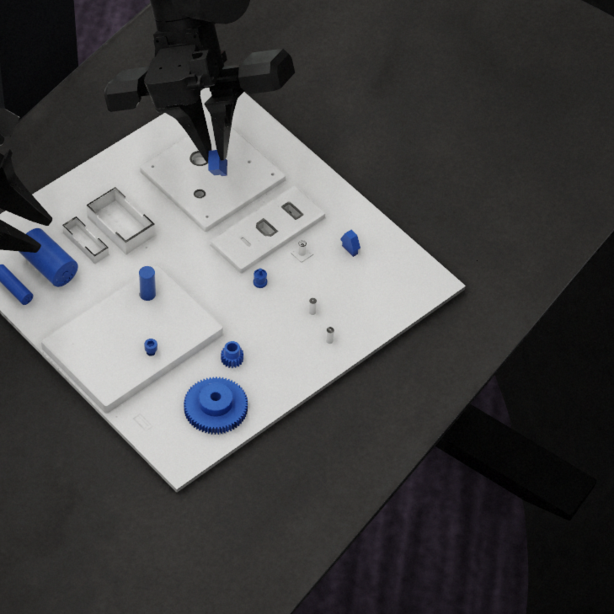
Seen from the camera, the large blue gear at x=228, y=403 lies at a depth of 2.26 m.
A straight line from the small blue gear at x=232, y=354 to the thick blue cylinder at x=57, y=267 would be 0.20 m long.
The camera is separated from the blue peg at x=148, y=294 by 2.33 m.
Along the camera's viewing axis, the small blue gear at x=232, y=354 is 2.29 m out.
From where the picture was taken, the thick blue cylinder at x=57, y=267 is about 2.34 m away.
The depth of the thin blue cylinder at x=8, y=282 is 2.35 m.
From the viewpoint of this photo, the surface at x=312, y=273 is 2.38 m away.
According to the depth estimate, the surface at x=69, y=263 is 2.34 m from the camera.
